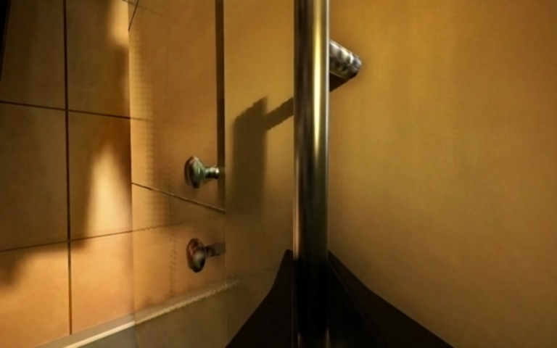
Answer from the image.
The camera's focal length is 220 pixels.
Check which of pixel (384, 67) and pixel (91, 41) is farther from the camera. Pixel (91, 41) is the farther one.
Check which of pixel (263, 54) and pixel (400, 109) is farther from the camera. Pixel (263, 54) is the farther one.
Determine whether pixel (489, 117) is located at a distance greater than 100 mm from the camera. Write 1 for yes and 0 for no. 0
